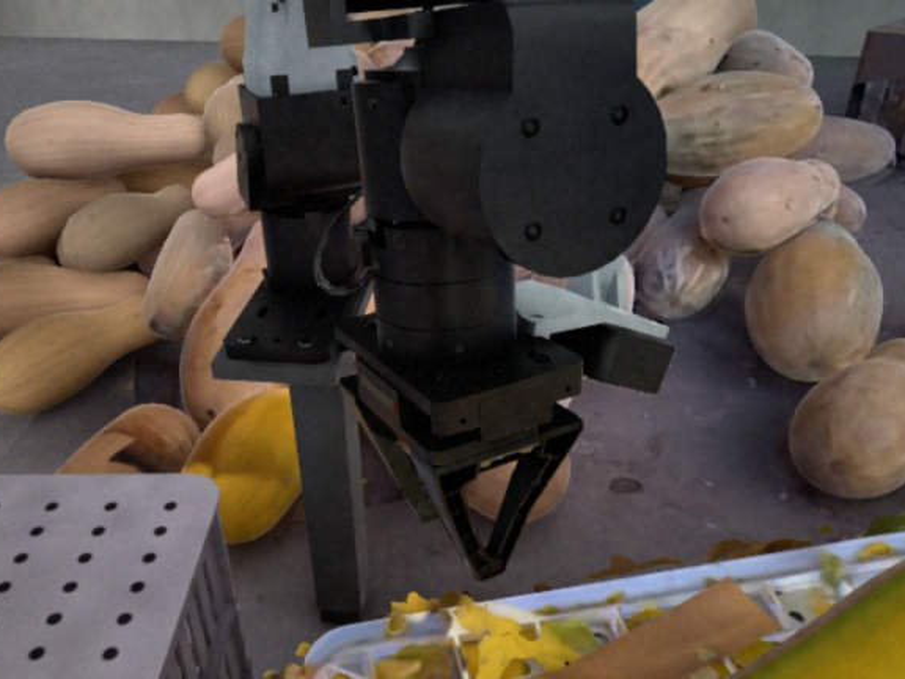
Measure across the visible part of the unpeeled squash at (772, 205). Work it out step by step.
True size ≈ 12.5 cm
Edge pixels: (742, 162), (792, 233)
Size in pixels = √((792 - 742)² + (233 - 162)²) = 87 px
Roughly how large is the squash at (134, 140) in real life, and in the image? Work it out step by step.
True size ≈ 30.3 cm
Edge pixels: (5, 140), (205, 140)
Size in pixels = 205 - 5 = 200 px
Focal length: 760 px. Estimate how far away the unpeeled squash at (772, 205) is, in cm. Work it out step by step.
Distance = focal length × true size / size in pixels = 760 × 12.5 / 87 = 109.2 cm
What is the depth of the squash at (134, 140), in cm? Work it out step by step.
Distance = focal length × true size / size in pixels = 760 × 30.3 / 200 = 115.1 cm
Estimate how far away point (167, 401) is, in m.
1.01
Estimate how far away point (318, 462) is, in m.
0.62
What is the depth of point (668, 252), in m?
1.08
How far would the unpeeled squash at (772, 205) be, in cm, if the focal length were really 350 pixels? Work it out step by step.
Distance = focal length × true size / size in pixels = 350 × 12.5 / 87 = 50.3 cm
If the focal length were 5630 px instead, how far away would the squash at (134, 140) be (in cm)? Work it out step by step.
Distance = focal length × true size / size in pixels = 5630 × 30.3 / 200 = 852.9 cm
